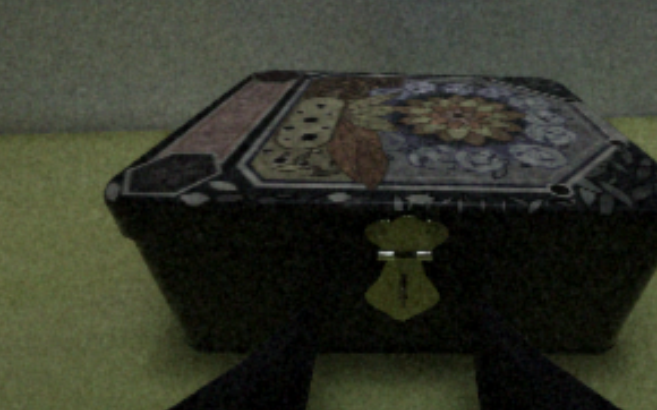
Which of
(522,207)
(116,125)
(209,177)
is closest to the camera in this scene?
(522,207)

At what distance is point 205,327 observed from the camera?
0.14 metres

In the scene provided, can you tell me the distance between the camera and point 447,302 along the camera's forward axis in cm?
11.0

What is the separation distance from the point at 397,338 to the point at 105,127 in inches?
11.71

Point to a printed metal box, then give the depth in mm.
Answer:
(540,184), 89 mm

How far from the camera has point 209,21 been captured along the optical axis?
27.3 centimetres

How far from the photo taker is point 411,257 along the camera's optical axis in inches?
3.78

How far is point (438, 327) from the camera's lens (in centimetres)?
11.8

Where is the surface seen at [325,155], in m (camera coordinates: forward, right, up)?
(0.116, 0.002, 0.017)

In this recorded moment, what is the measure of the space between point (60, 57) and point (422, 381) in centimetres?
32.6

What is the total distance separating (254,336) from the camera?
137 mm

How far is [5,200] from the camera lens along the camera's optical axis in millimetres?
253

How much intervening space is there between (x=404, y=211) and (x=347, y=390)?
0.07 metres

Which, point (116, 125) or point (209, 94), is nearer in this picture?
point (209, 94)

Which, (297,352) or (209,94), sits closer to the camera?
(297,352)

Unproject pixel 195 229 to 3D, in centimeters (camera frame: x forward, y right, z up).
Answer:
(10.7, -3.2, -0.6)

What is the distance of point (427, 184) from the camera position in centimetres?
9.6

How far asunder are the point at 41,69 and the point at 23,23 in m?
0.03
